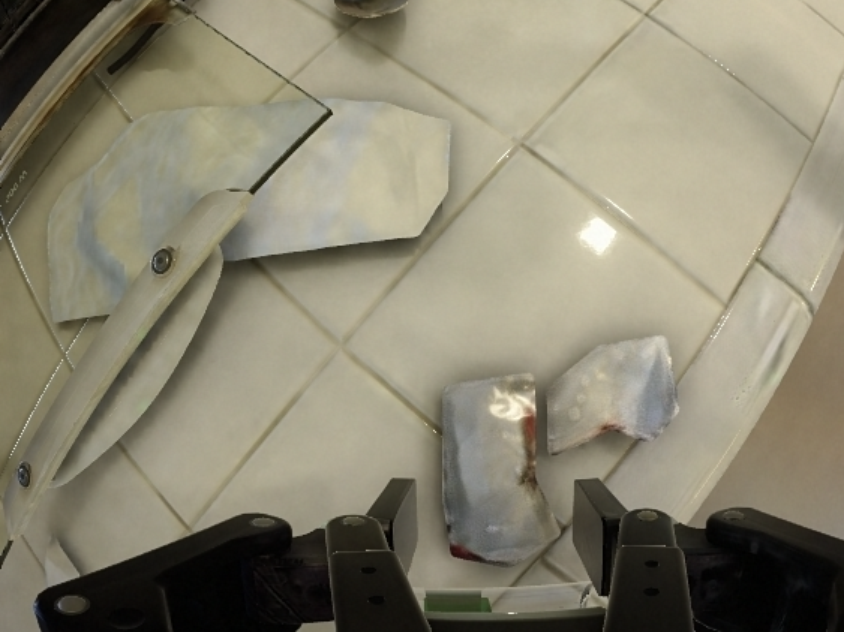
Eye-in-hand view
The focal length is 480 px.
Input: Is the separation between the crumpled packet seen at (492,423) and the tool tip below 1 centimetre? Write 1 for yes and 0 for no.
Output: 0
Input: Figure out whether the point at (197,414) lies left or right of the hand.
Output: Easy: left.
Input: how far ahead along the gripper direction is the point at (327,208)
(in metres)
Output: 0.028 metres forward.
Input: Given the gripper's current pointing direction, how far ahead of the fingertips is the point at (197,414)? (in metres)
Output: Around 0.036 metres to go.
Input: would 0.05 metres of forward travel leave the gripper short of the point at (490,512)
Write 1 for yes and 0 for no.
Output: 0
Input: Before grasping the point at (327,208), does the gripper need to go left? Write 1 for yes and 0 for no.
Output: 1
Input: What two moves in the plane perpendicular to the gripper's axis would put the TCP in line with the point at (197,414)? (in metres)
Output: It's 0.123 metres left and 0.016 metres up in the gripper's frame.
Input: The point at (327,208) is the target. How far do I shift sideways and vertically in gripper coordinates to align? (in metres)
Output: Move 0.062 metres left and 0.099 metres up.
